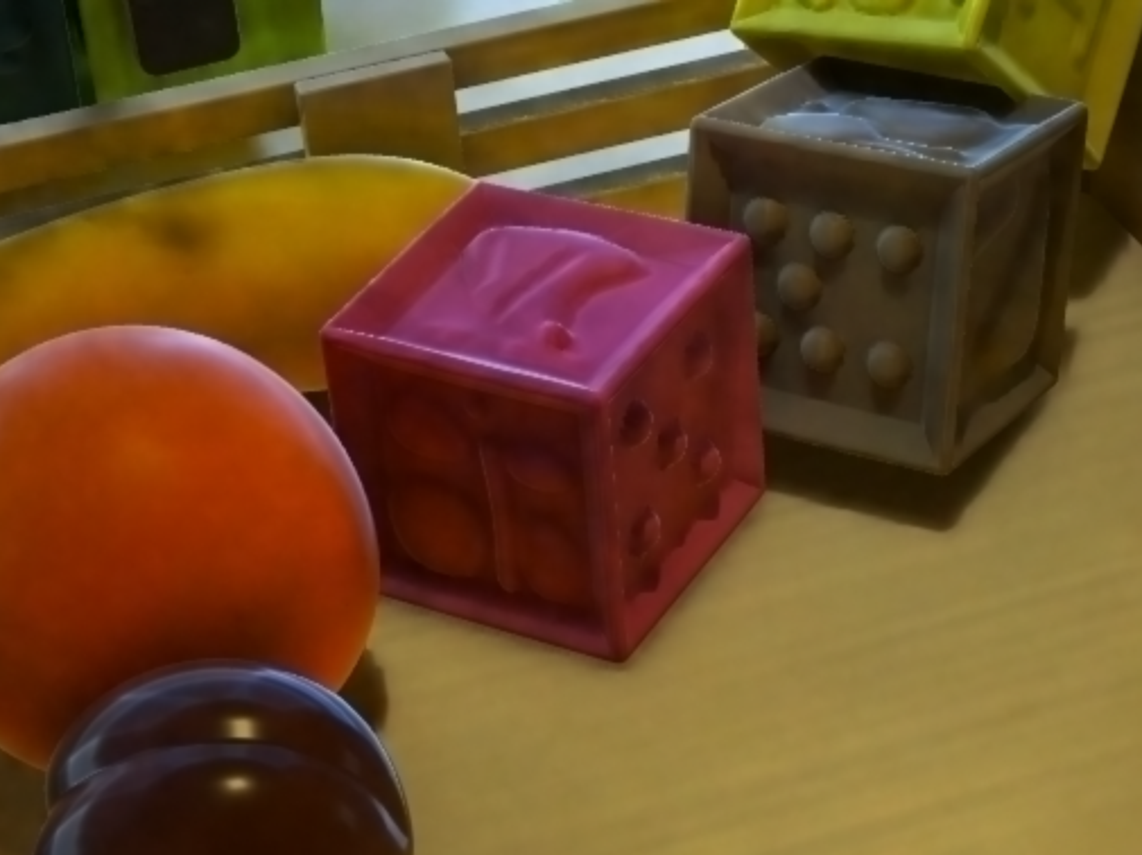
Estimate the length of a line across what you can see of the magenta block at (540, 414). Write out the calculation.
Actual span ≈ 7.5 cm
Edges: (498, 628), (583, 201)
Apparent span = √((583 − 498)² + (628 − 201)²) = 435 px
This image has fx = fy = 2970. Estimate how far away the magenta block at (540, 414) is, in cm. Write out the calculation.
Depth = focal length × actual span ÷ apparent span = 2970 × 7.5 ÷ 435 = 51.2 cm
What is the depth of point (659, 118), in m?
0.60
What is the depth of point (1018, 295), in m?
0.53
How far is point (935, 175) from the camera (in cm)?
49.2
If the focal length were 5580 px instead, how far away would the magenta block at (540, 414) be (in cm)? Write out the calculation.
Depth = focal length × actual span ÷ apparent span = 5580 × 7.5 ÷ 435 = 96.2 cm
